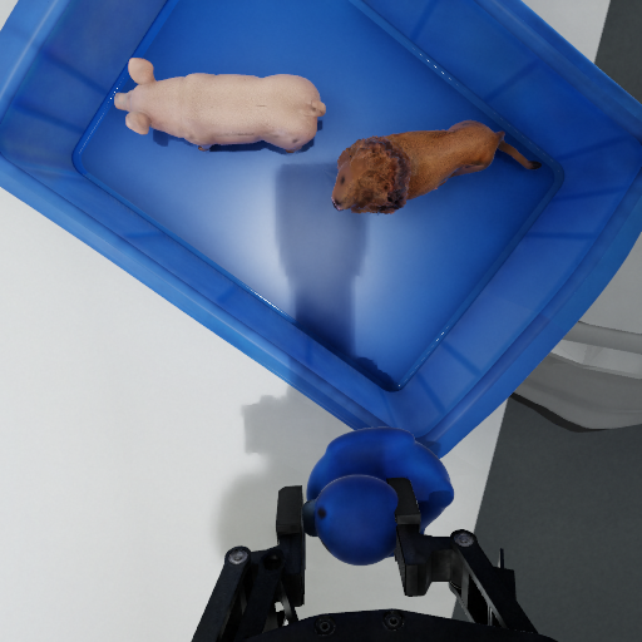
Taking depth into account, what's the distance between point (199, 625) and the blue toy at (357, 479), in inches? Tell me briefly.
distance from point (199, 625) to the blue toy at (357, 479) is roughly 2.4 in
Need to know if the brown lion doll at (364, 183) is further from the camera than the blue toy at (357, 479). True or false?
true
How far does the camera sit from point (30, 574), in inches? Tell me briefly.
Point (30, 574) sits 12.1 in from the camera.
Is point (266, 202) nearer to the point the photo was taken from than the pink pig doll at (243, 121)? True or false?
false
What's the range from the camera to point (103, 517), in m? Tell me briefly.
The depth of point (103, 517) is 0.302 m.
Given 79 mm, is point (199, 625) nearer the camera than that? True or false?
false
